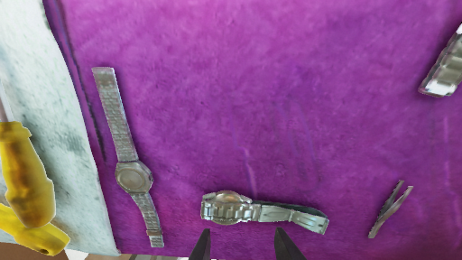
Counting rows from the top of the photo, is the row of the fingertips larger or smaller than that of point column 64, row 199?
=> larger
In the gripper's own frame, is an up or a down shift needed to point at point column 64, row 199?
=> down
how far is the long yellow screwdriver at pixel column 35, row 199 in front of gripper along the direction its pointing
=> 41 mm
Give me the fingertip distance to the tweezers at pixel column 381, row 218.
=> 175 mm
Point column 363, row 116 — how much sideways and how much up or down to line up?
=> 105 mm to the right; 52 mm up
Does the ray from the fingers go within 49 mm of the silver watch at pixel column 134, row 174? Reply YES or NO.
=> NO
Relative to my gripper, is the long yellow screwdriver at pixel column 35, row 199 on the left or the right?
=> left
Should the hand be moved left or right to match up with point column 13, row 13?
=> left
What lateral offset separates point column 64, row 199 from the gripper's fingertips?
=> 183 mm to the left
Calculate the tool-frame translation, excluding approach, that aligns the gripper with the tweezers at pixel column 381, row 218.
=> 154 mm to the right; 59 mm down
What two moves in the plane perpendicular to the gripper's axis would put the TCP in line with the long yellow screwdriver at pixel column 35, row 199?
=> 176 mm to the left; 15 mm down
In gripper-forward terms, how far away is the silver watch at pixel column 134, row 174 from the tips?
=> 56 mm
